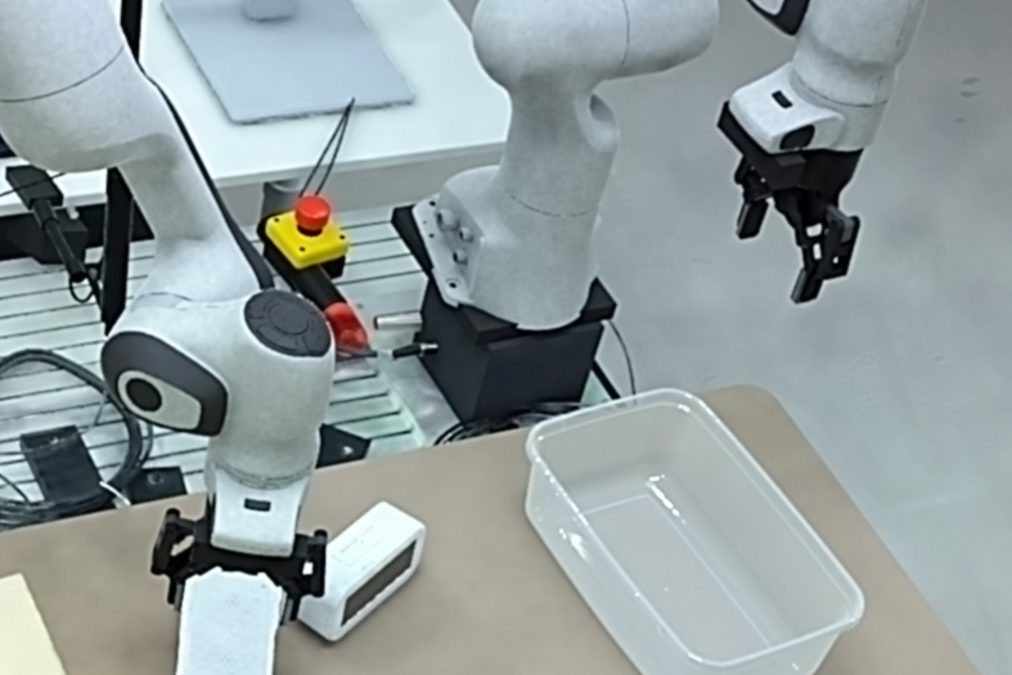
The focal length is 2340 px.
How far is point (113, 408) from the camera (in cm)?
247.1
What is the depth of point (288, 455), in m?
1.831
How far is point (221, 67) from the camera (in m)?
2.769
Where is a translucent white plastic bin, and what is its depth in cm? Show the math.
Location: (714, 626)
Opposite edges: (594, 613), (767, 475)
Apparent span = sqrt((767 - 594)^2 + (613 - 475)^2) = 221 px
Real span: about 21.9 cm
Distance from the camera = focal length * real span / apparent span = 2340 * 21.9 / 221 = 231.9 cm
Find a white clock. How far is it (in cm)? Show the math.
Location: (382, 539)
Opposite edges: (302, 619), (415, 520)
Apparent span = sqrt((415 - 302)^2 + (619 - 520)^2) = 150 px
Real span: about 14.0 cm
Distance from the camera = focal length * real span / apparent span = 2340 * 14.0 / 150 = 218.4 cm
